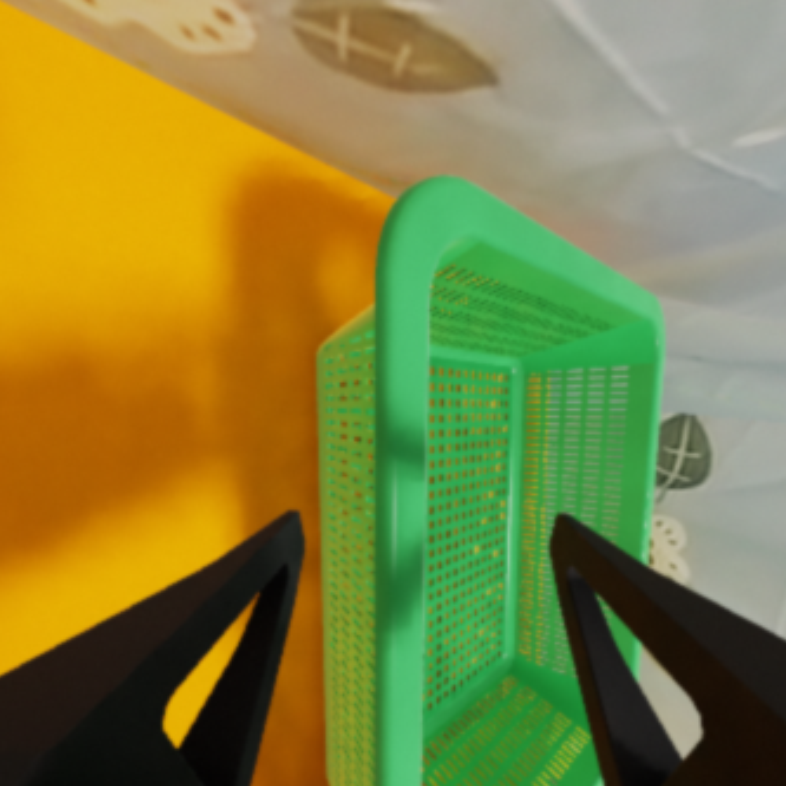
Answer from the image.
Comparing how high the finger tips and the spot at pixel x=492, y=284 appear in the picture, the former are lower.
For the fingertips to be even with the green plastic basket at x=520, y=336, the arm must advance 17.7 centimetres.
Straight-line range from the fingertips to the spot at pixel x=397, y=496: 1.2 centimetres.
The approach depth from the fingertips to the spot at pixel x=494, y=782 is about 1.9 centimetres.
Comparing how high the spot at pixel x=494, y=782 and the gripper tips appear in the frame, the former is lower.
